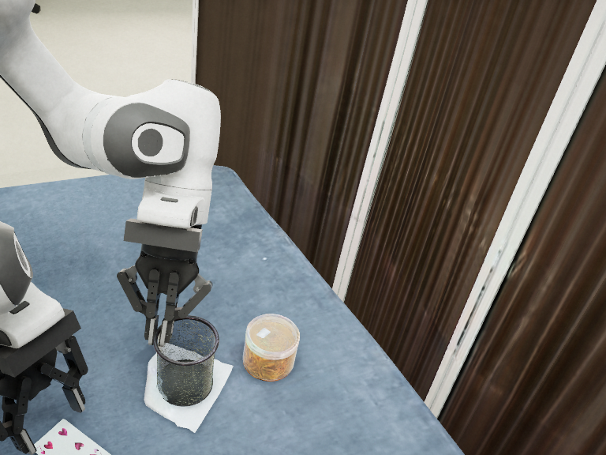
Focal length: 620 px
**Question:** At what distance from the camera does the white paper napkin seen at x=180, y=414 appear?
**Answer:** roughly 86.4 cm

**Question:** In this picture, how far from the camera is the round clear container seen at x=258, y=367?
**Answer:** roughly 91.8 cm

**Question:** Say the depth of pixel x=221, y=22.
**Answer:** roughly 153.4 cm

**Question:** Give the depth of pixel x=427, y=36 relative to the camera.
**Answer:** roughly 123.2 cm

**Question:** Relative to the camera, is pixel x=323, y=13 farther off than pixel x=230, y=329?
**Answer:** yes

